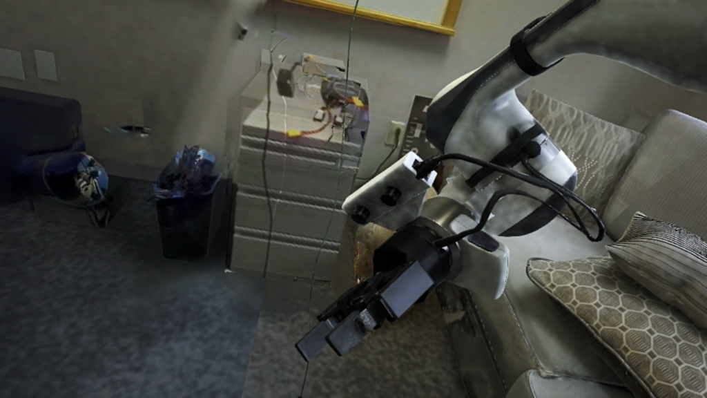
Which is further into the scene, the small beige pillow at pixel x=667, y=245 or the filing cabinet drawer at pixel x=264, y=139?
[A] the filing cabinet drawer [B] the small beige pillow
A
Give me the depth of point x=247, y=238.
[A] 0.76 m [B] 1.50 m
B
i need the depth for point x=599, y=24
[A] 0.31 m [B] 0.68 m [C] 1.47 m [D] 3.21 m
A
